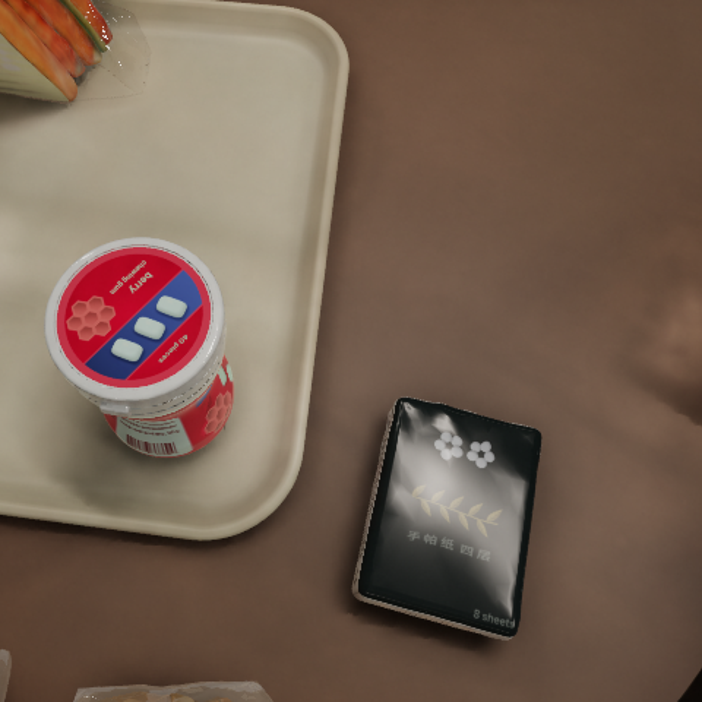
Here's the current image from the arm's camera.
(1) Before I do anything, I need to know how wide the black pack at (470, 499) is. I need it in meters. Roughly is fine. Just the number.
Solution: 0.06
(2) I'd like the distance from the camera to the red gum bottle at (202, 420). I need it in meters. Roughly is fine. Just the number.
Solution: 0.25
